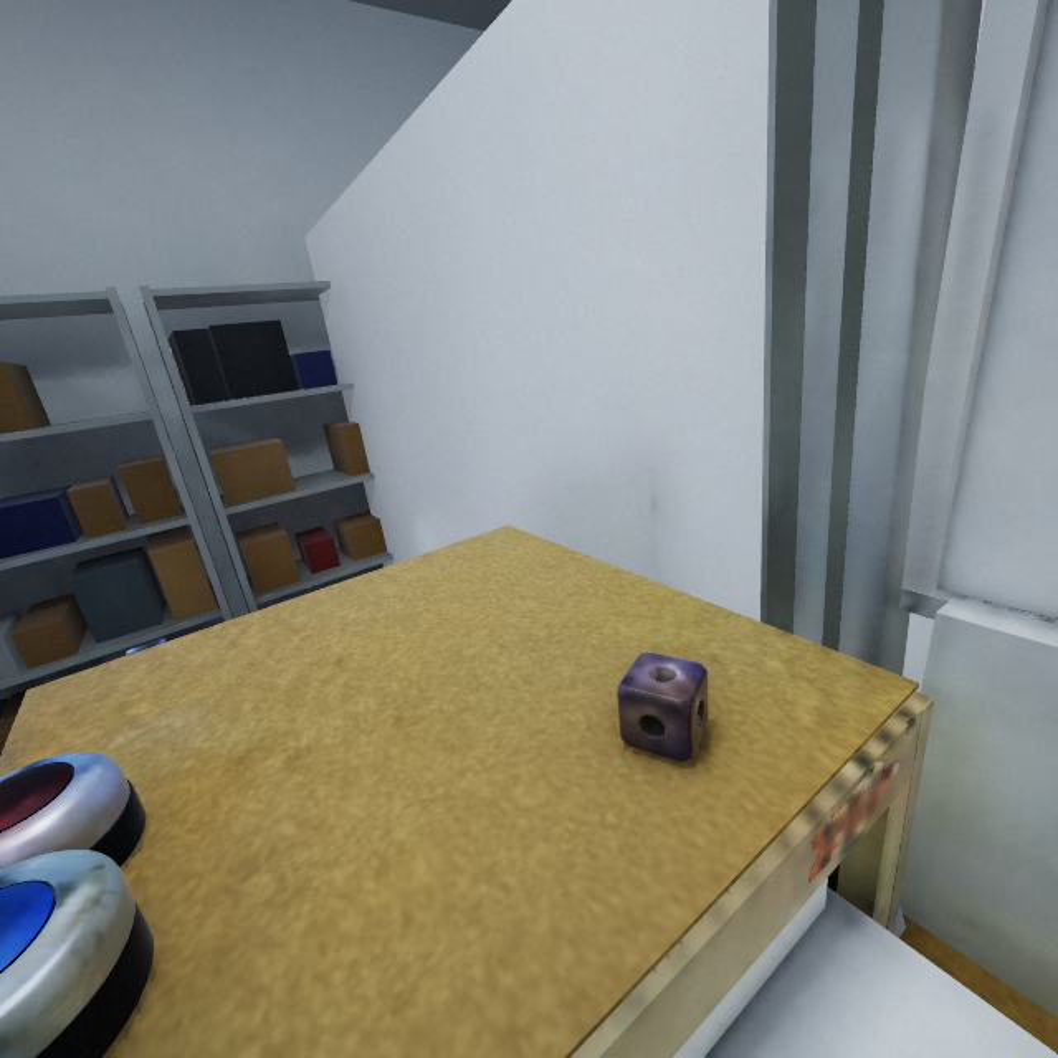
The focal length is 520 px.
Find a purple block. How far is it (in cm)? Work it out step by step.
Pixel: (675, 708)
Opposite edges: (651, 753), (673, 656)
Size in pixels = √((673 - 651)² + (753 - 656)²) = 99 px
Real size ≈ 4.6 cm
Depth = focal length · real size / size in pixels = 520 · 4.6 / 99 = 24.2 cm
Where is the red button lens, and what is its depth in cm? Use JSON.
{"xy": [35, 791], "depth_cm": 21.4}
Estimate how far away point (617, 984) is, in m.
0.160
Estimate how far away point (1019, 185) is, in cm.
23.2
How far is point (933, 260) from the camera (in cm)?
25.1
